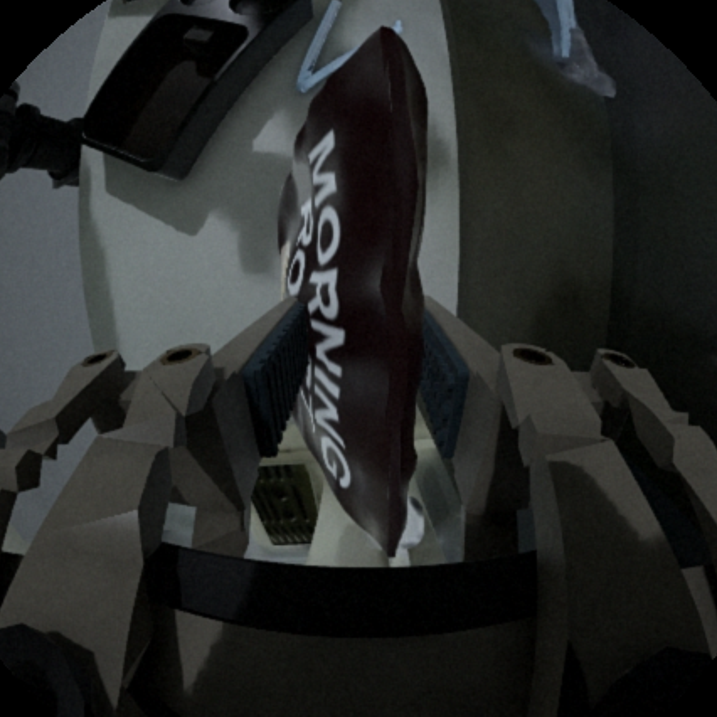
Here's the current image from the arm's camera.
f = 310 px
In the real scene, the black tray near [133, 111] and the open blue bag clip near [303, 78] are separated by 0.20 m, point to point.
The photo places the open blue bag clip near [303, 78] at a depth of 0.22 m.
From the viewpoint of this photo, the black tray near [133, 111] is 0.21 m away.
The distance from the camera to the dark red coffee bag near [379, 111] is 0.04 m.
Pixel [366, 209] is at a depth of 0.06 m.
